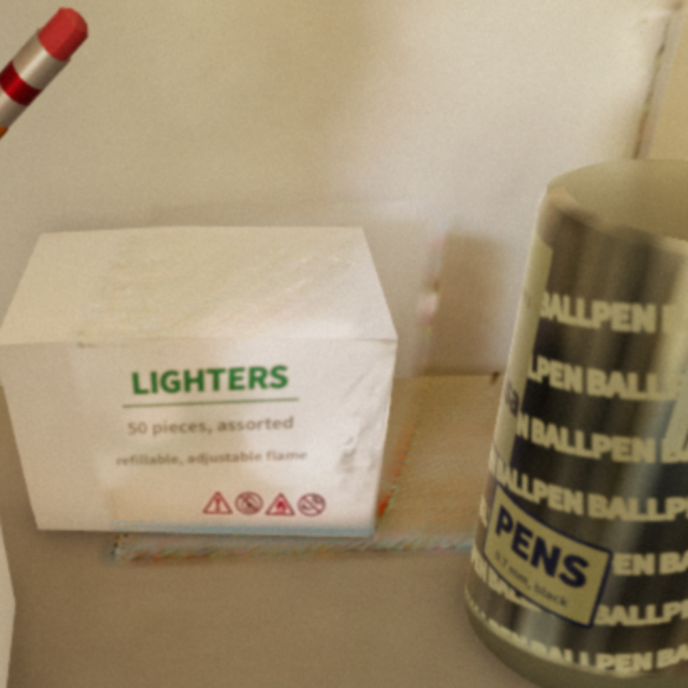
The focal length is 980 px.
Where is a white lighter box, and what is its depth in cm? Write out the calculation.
Pixel: (108, 393)
Opposite edges: (0, 373), (392, 383)
Apparent size = sqrt((392 - 0)^2 + (383 - 373)^2) = 392 px
Real size: about 13.9 cm
Distance from the camera = focal length * real size / apparent size = 980 * 13.9 / 392 = 34.8 cm
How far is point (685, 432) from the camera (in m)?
0.258
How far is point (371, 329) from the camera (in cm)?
34.3
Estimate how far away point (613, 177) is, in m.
0.286
